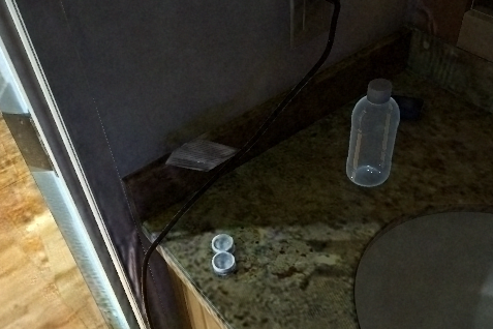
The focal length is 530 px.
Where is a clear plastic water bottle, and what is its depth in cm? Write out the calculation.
Position in the image: (366, 156)
Opposite edges: (350, 139), (393, 143)
Size in pixels = sqrt((393 - 350)^2 + (143 - 139)^2) = 43 px
Physical size ≈ 5.5 cm
Depth = focal length * physical size / size in pixels = 530 * 5.5 / 43 = 67.8 cm
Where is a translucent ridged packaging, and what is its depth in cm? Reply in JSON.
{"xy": [177, 158], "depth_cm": 74.1}
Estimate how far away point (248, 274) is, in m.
0.706
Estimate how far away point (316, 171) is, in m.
0.810
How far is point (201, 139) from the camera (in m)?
0.780
